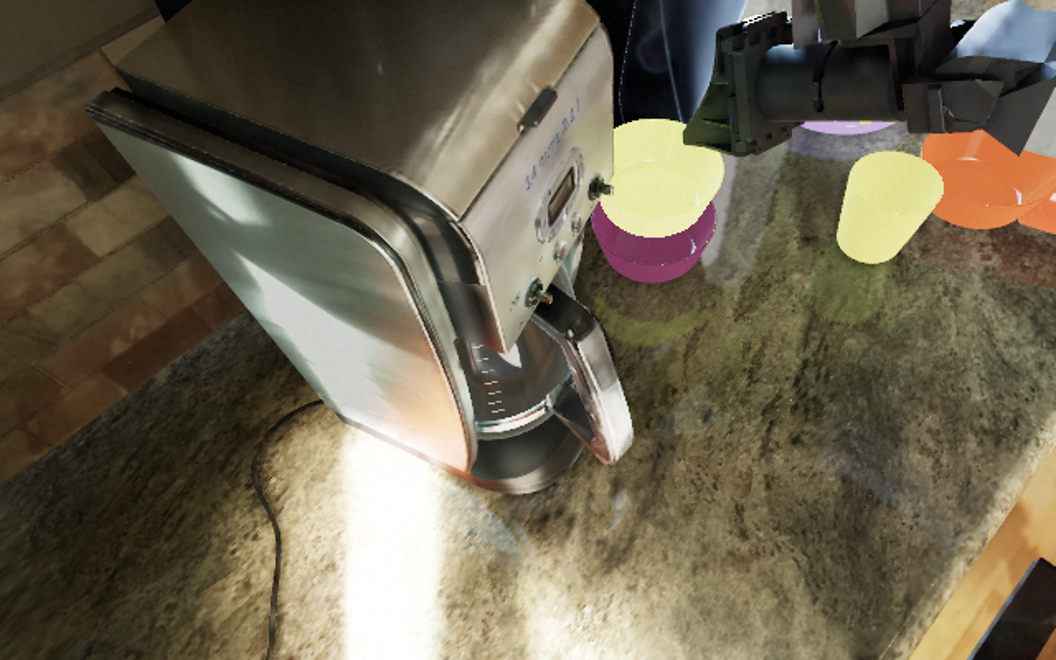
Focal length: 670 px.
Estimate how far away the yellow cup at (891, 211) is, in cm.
59.1
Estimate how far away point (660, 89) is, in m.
0.739
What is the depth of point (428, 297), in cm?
33.4
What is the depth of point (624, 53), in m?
0.706
